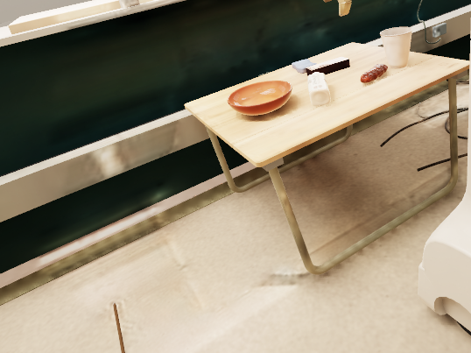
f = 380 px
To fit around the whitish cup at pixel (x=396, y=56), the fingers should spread 83 millimeters.
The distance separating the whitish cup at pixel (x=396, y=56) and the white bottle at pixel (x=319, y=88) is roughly 329 millimeters.
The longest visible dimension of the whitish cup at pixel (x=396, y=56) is 148 millimeters.
